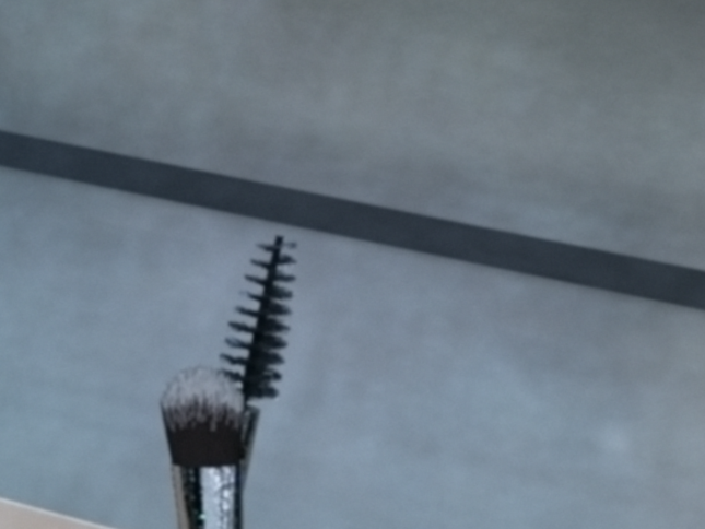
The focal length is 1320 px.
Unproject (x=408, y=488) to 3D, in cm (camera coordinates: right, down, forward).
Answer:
(5.3, 21.3, 126.7)

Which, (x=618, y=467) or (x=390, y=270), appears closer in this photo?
(x=618, y=467)

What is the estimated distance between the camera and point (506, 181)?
1.628 metres

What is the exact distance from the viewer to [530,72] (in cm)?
180.6

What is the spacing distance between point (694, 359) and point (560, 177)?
316 millimetres

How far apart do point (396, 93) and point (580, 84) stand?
24.6 centimetres

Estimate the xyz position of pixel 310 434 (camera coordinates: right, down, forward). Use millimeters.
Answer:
(-41, 168, 1308)

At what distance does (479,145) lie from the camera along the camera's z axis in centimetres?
167.9

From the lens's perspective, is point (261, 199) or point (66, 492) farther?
point (261, 199)

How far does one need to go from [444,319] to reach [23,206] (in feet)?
1.680

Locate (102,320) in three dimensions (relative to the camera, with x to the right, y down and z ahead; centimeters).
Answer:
(-26.9, 6.0, 140.6)

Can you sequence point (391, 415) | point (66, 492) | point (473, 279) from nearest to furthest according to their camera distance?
1. point (66, 492)
2. point (391, 415)
3. point (473, 279)

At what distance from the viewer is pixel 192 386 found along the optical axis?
0.562 ft

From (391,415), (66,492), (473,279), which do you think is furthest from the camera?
(473,279)

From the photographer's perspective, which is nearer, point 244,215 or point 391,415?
point 391,415

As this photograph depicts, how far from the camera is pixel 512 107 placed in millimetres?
1744

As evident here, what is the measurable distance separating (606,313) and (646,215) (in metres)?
0.183

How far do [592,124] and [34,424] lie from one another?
0.828 m

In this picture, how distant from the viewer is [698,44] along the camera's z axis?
1880 millimetres

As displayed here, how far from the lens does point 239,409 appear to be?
17.3 cm

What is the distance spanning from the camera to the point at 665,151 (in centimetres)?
169.2

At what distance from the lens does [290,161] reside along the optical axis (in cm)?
163.3

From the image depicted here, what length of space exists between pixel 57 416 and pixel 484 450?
16.70 inches
